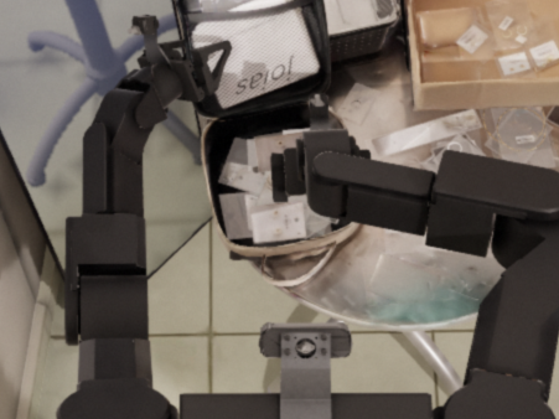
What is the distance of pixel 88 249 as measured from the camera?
188.8cm

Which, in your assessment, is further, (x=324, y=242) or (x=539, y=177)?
(x=324, y=242)

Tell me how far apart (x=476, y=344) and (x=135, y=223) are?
0.511 meters

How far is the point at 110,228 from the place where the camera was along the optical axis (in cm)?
190.8

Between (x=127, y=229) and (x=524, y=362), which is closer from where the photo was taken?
(x=524, y=362)

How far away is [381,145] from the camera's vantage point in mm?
2235

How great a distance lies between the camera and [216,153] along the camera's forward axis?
7.310 ft

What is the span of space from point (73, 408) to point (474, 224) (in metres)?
0.547

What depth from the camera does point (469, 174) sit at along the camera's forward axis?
5.848 feet

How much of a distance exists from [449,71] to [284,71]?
0.792 feet

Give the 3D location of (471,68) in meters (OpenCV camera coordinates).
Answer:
(0.281, -0.206, 2.161)

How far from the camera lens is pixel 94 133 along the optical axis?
6.558ft

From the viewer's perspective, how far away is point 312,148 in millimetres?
1859

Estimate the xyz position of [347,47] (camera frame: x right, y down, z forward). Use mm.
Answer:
(104, -247, 2249)

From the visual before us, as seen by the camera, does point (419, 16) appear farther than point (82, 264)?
Yes

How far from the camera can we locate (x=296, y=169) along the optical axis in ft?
6.466

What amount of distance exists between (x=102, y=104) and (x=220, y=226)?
27.1cm
